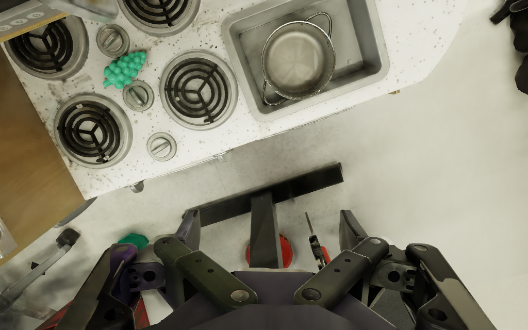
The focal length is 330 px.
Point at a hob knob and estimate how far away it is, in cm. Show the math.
Pixel: (112, 38)
Opposite edges: (106, 49), (116, 30)
Apparent size = sqrt((116 - 106)**2 + (49 - 30)**2) = 21 px
Physical size ~ 3.6 cm
Depth = focal length * physical size / apparent size = 330 * 3.6 / 21 = 56.6 cm
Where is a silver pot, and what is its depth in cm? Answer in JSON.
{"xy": [278, 54], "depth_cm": 62.4}
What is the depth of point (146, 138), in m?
0.598
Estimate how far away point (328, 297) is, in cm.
11.2
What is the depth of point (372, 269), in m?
0.139
